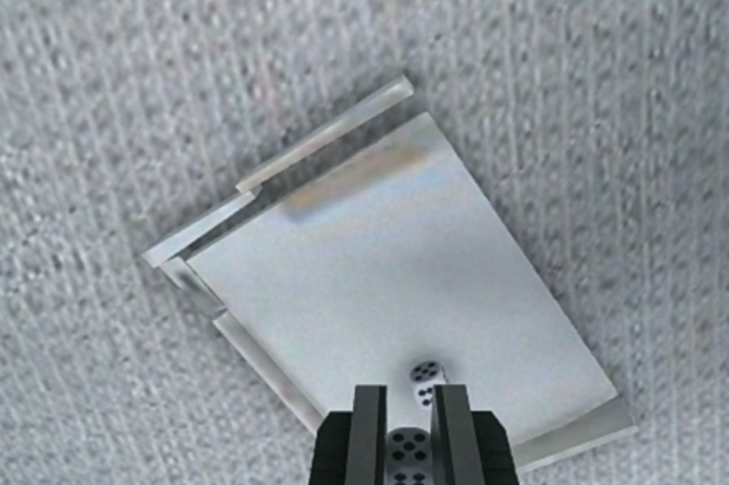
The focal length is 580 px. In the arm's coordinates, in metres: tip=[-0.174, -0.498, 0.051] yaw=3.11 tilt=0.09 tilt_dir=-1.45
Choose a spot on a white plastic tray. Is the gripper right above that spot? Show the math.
White plastic tray: at (332, 301)
Spot straight below the gripper: (406, 276)
Offset right in the image ≈ -0.024 m
Offset up in the image ≈ -0.009 m
Image right, in the arm's axes = (cos(yaw), sin(yaw)) = (cos(3.11), sin(3.11)) = (-1.000, 0.032)
Image up, in the arm's axes = (-sin(yaw), cos(yaw)) = (-0.032, -1.000)
Move = offset right × image right + offset up × image up = -0.024 × (-1.000, 0.032) + (-0.009) × (-0.032, -1.000) = (0.024, 0.008) m
New position = tip + move = (-0.174, -0.498) + (0.024, 0.008) = (-0.150, -0.490) m
Distance to move = √(0.024² + 0.008²) = 0.025 m
Lined up (within 0.02 m)? 0.025 ≥ 0.02, so no
